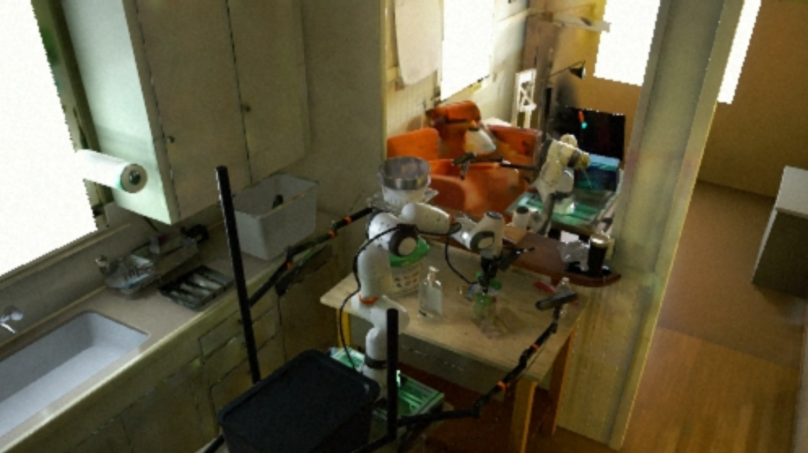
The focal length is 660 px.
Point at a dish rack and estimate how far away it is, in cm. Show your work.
Pixel: (152, 267)
Edge pixels: (108, 275), (186, 230)
Apparent size = √((186 − 108)² + (275 − 230)²) = 90 px
True size ≈ 39.8 cm
Depth = focal length × true size ÷ apparent size = 660 × 39.8 ÷ 90 = 291.9 cm
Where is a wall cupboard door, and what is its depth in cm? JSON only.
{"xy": [262, 88], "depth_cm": 295.8}
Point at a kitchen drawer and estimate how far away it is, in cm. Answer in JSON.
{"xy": [230, 359], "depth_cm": 304.2}
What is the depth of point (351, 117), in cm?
321.2
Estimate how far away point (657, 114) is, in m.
2.565
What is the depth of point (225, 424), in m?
2.114
